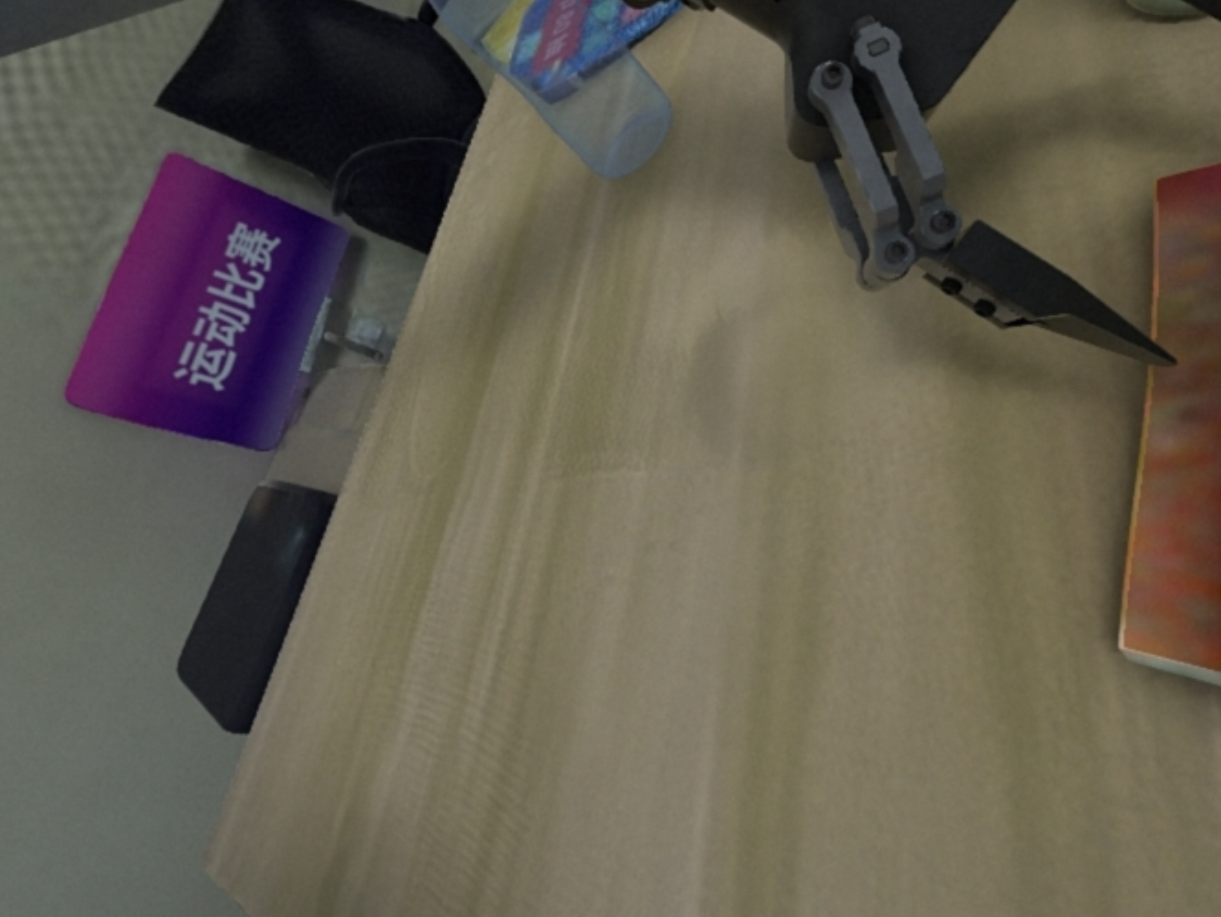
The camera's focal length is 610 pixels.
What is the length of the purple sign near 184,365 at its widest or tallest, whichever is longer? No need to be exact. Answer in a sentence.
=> The maximum extent of the purple sign near 184,365 is roughly 0.6 m.
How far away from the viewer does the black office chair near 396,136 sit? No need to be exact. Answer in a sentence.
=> The camera sees the black office chair near 396,136 at a depth of 1.5 m.
